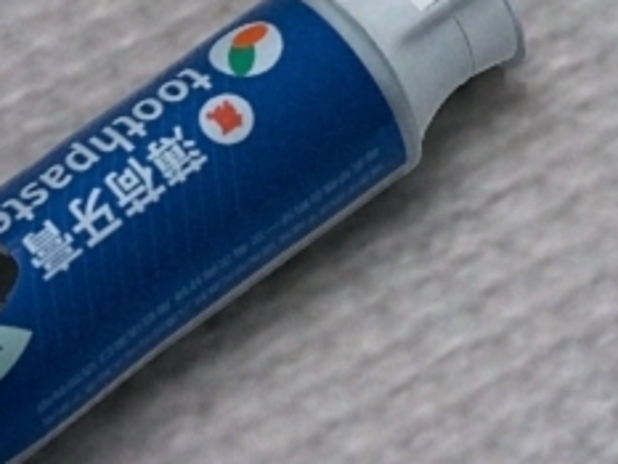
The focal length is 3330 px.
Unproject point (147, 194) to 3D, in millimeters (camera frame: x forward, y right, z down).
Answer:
(518, -25, -6)

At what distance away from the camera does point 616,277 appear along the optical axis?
54.0cm

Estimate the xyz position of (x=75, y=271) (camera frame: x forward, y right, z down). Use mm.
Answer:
(513, -36, 6)

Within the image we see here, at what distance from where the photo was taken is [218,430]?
1.744 feet

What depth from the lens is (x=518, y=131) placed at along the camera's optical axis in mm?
560

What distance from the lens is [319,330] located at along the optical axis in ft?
1.774

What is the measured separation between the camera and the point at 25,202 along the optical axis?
0.520 m

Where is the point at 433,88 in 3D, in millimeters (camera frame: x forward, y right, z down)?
(542, 20, -23)

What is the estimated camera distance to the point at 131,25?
582 mm

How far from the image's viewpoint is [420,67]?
1.767ft

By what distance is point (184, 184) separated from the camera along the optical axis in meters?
0.520

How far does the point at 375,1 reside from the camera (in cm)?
53.8

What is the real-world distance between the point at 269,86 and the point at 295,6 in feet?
0.053
